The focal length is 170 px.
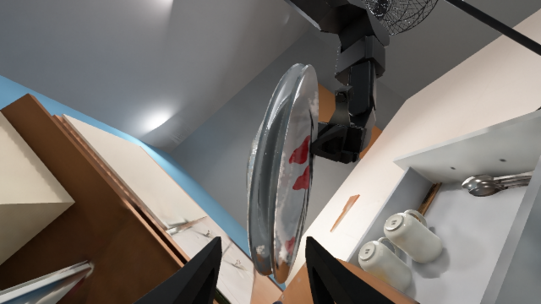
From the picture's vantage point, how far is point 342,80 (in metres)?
0.490

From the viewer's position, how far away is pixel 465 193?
0.441m

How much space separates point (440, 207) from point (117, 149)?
3.927ft

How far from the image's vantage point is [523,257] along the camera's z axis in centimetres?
21.8

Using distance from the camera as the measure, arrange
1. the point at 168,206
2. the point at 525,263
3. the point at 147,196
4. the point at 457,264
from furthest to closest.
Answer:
the point at 168,206
the point at 147,196
the point at 457,264
the point at 525,263

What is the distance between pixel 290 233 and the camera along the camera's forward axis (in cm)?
21.6

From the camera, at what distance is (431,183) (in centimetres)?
55.1

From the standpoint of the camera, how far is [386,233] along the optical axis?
1.442ft

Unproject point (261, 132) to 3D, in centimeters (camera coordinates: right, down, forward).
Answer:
(-0.5, -1.2, 10.4)

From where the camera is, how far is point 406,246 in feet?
1.330

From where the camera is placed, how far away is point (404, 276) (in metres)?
0.397

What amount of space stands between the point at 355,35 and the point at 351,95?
27.6 cm

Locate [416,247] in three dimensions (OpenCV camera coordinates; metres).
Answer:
(0.343, 0.226, 0.396)

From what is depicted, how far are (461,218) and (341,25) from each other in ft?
1.888

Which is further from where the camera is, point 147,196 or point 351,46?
point 147,196

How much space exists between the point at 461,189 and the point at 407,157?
143 millimetres

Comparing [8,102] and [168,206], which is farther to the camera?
[8,102]
